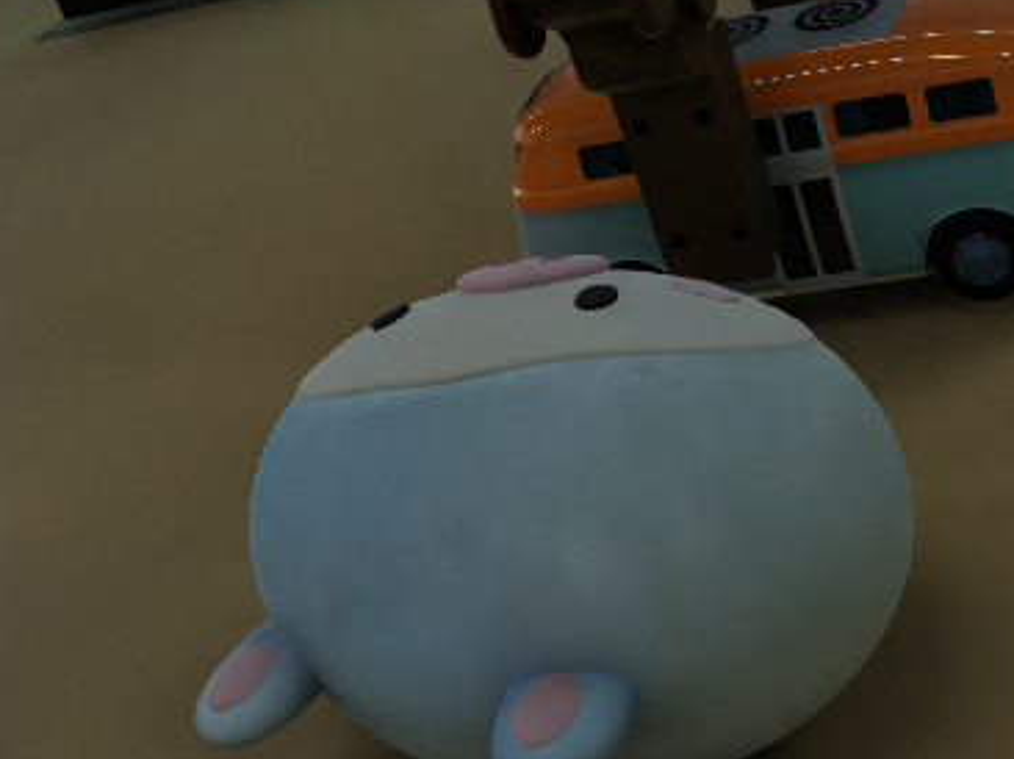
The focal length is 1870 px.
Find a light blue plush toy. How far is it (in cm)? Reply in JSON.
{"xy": [585, 425], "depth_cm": 23.7}
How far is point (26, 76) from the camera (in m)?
0.759
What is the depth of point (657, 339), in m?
0.243
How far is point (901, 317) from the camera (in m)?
0.373
